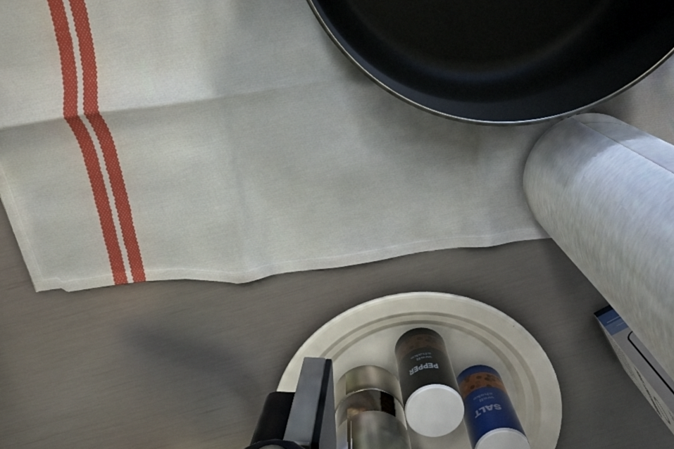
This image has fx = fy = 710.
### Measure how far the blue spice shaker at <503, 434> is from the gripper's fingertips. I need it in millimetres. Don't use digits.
Three hundred twenty-six millimetres

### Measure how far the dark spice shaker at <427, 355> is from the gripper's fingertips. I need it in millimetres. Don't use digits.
Three hundred thirty-seven millimetres

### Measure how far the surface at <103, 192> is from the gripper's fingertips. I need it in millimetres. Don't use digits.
Four hundred five millimetres

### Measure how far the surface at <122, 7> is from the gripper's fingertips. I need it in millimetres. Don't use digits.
Three hundred ninety-five millimetres

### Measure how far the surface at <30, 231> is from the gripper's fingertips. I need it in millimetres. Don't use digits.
Four hundred thirty-nine millimetres

